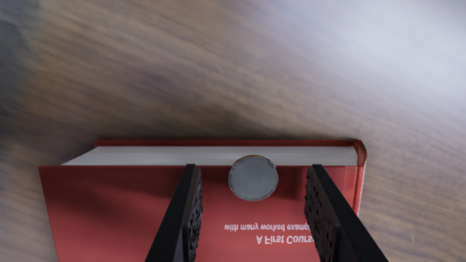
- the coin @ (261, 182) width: 24mm
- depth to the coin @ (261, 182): 170mm
